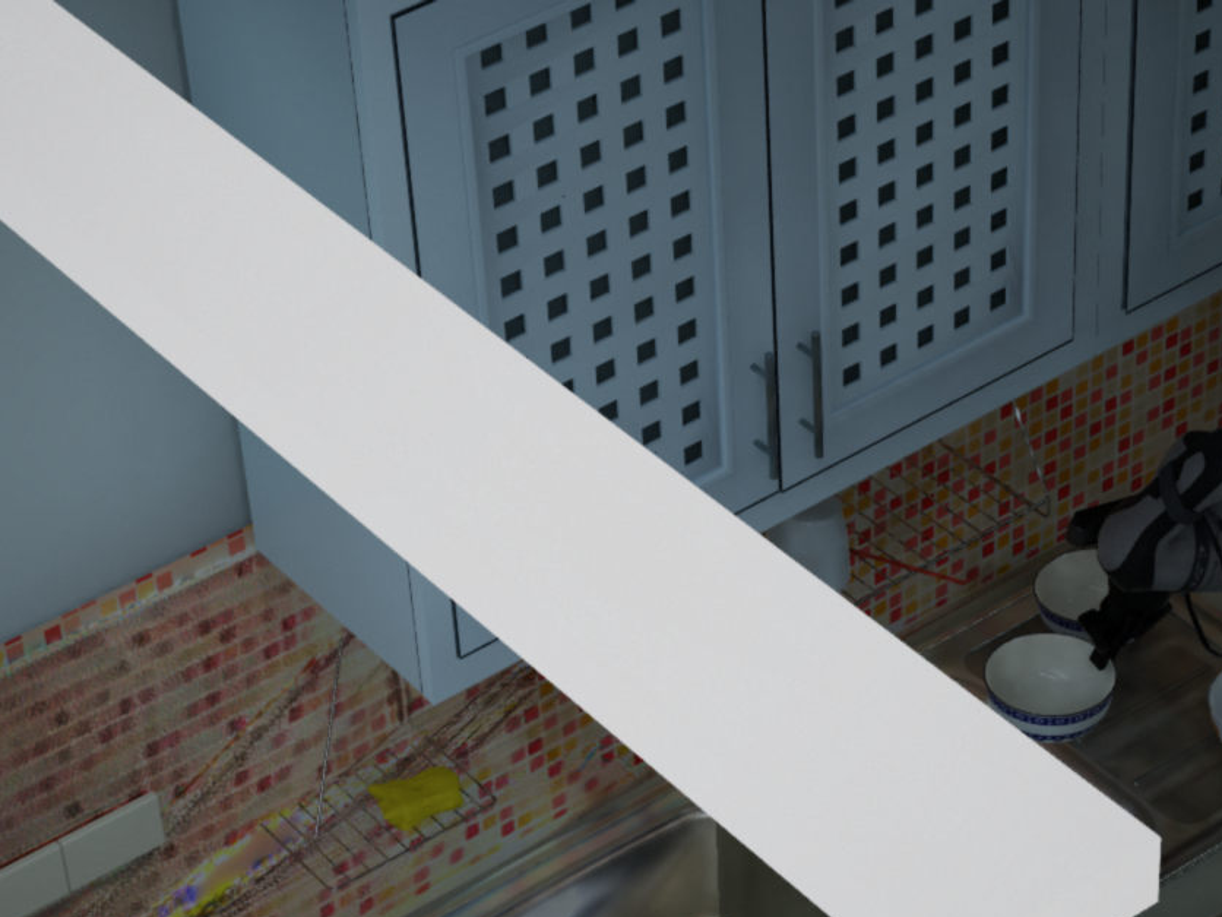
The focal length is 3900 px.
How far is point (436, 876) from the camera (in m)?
4.492
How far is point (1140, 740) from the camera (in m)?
4.655
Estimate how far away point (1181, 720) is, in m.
4.679
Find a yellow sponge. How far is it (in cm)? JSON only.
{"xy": [436, 796], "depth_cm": 424.3}
